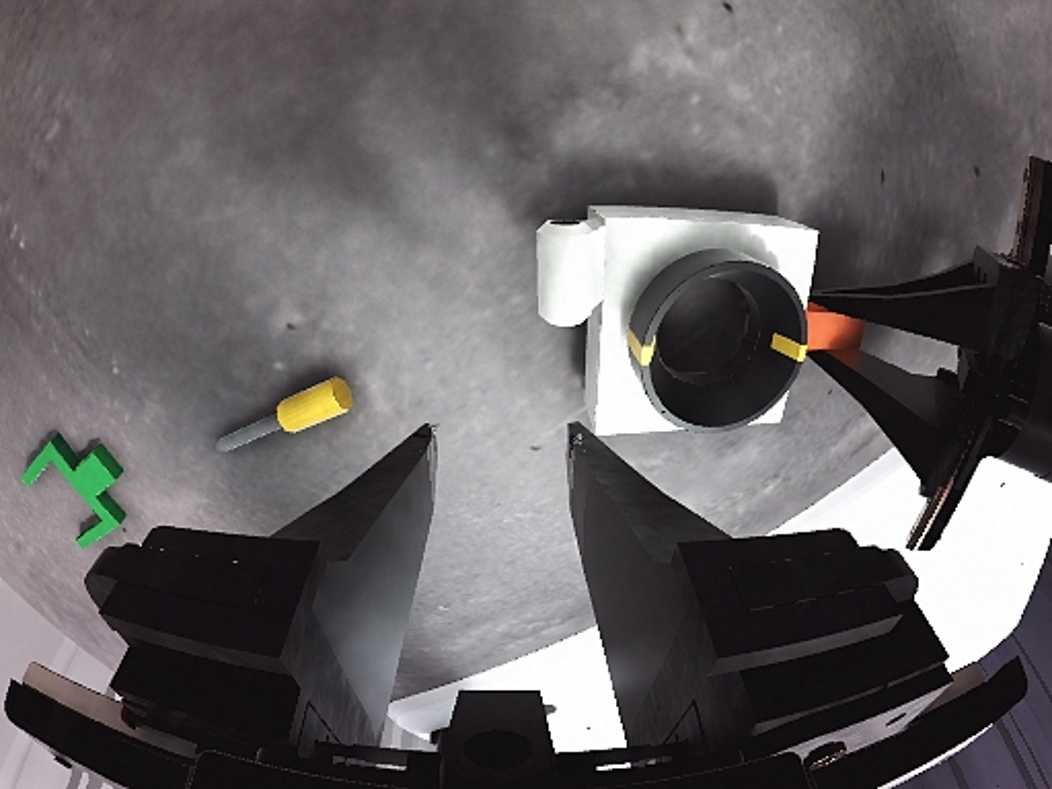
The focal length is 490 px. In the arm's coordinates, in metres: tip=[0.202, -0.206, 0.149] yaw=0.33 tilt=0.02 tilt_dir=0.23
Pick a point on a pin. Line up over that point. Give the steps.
Pin: at (337, 395)
Going straight down, the gripper lands at: (499, 331)
Error right in the picture: about -0.067 m
Error up in the picture: about -0.022 m
Picture right, in the arm's axes = (cos(yaw), sin(yaw)) = (cos(0.33), sin(0.33)) = (0.946, 0.324)
Picture up, in the arm's axes = (-sin(yaw), cos(yaw)) = (-0.324, 0.946)
Move = error right * picture right + error up * picture up = -0.067 * (0.946, 0.324) + (-0.022) * (-0.324, 0.946) = (-0.056, -0.043) m
Target = tip + move = (0.202, -0.206) + (-0.056, -0.043) = (0.146, -0.249) m
Distance to move = sqrt((-0.056)^2 + (-0.043)^2) = 0.071 m
Already lined up (within 0.02 m)? 0.071 >= 0.02, so no
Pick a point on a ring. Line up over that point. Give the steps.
Ring: at (699, 397)
Going straight down, the gripper lands at: (499, 331)
Error right in the picture: about 0.072 m
Error up in the picture: about -0.009 m
Picture right, in the arm's axes = (cos(yaw), sin(yaw)) = (cos(0.33), sin(0.33)) = (0.946, 0.324)
Picture up, in the arm's axes = (-sin(yaw), cos(yaw)) = (-0.324, 0.946)
Move = error right * picture right + error up * picture up = 0.072 * (0.946, 0.324) + (-0.009) * (-0.324, 0.946) = (0.071, 0.015) m
Target = tip + move = (0.202, -0.206) + (0.071, 0.015) = (0.273, -0.191) m
Distance to move = sqrt(0.071^2 + 0.015^2) = 0.073 m
Already lined up (within 0.02 m)? 0.073 >= 0.02, so no
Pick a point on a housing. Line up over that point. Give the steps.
Housing: at (594, 251)
Going straight down, the gripper lands at: (499, 331)
Error right in the picture: about 0.027 m
Error up in the picture: about 0.042 m
Picture right, in the arm's axes = (cos(yaw), sin(yaw)) = (cos(0.33), sin(0.33)) = (0.946, 0.324)
Picture up, in the arm's axes = (-sin(yaw), cos(yaw)) = (-0.324, 0.946)
Move = error right * picture right + error up * picture up = 0.027 * (0.946, 0.324) + 0.042 * (-0.324, 0.946) = (0.012, 0.048) m
Target = tip + move = (0.202, -0.206) + (0.012, 0.048) = (0.214, -0.158) m
Distance to move = sqrt(0.012^2 + 0.048^2) = 0.049 m
Already lined up (within 0.02 m)? 0.049 >= 0.02, so no
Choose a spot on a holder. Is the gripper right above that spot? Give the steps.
Holder: at (99, 467)
Going straight down, the gripper lands at: (499, 331)
Error right in the picture: about -0.233 m
Error up in the picture: about -0.070 m
Picture right, in the arm's axes = (cos(yaw), sin(yaw)) = (cos(0.33), sin(0.33)) = (0.946, 0.324)
Picture up, in the arm's axes = (-sin(yaw), cos(yaw)) = (-0.324, 0.946)
Move = error right * picture right + error up * picture up = -0.233 * (0.946, 0.324) + (-0.070) * (-0.324, 0.946) = (-0.198, -0.142) m
Target = tip + move = (0.202, -0.206) + (-0.198, -0.142) = (0.004, -0.348) m
Distance to move = sqrt((-0.198)^2 + (-0.142)^2) = 0.244 m
Lined up (within 0.02 m)? 0.244 >= 0.02, so no
